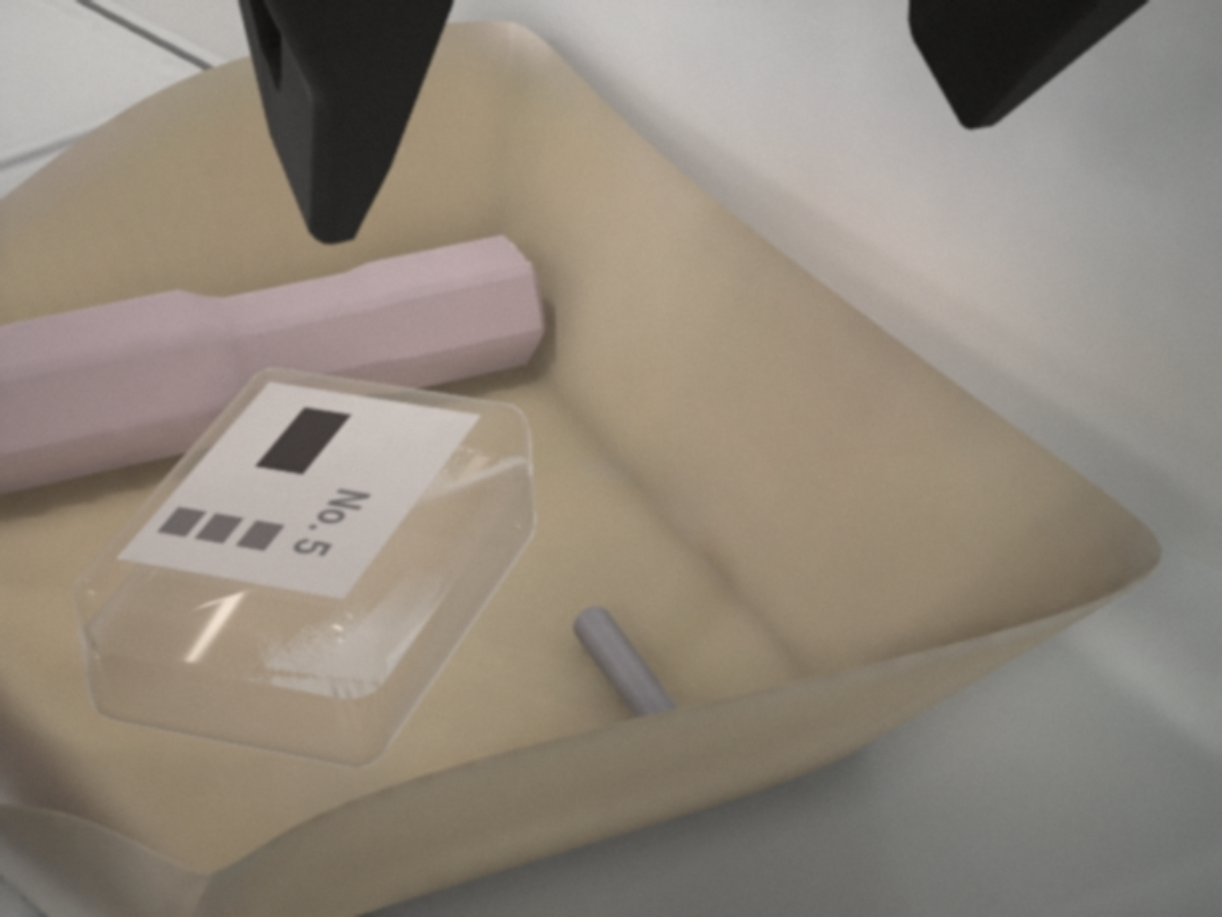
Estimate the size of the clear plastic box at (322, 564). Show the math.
Real size ≈ 4.7 cm
Endpoints: (123, 525), (491, 598)
Apparent size = √((491 − 123)² + (598 − 525)²) = 375 px
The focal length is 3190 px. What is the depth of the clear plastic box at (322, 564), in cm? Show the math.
Distance from the camera = focal length × real size ÷ apparent size = 3190 × 4.7 ÷ 375 = 40.0 cm
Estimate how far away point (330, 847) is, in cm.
32.7
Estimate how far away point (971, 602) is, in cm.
37.8
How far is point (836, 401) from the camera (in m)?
0.409
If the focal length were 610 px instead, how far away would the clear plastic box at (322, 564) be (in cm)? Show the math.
Distance from the camera = focal length × real size ÷ apparent size = 610 × 4.7 ÷ 375 = 7.6 cm
